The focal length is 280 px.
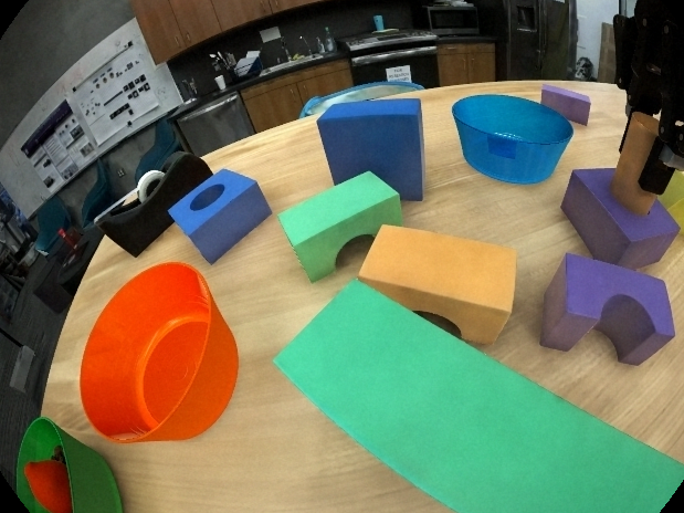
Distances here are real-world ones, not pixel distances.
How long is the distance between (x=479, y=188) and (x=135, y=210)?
0.349 meters

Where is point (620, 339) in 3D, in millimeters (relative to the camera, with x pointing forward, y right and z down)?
(98, 159, 48)

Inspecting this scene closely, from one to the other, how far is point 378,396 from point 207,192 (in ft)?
0.837

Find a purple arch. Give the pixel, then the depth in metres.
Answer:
(620, 301), 0.092 metres

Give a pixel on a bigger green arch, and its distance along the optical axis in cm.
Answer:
[476,437], 4.9 cm

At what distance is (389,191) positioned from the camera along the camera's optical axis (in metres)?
0.175

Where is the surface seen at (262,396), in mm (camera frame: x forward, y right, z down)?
(143, -46, 80)

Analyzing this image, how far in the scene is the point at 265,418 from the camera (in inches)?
5.26

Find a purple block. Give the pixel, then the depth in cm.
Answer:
(588, 209), 14.3 cm

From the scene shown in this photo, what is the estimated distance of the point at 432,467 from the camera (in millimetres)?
47

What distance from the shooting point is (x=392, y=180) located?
0.698ft

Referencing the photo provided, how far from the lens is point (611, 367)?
9.7cm

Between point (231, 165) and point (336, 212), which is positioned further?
point (231, 165)

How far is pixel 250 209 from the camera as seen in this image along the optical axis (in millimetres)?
234

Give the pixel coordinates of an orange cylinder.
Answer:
[624,174]

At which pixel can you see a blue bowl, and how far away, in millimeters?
(516, 154), 180 millimeters

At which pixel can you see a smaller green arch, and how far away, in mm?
[369,195], 176 mm

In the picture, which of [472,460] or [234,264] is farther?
[234,264]

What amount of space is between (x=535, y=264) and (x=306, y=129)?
1.133ft

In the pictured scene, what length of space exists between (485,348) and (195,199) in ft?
0.877

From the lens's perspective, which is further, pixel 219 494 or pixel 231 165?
pixel 231 165

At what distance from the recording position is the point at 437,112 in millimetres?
338

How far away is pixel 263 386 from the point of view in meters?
0.147
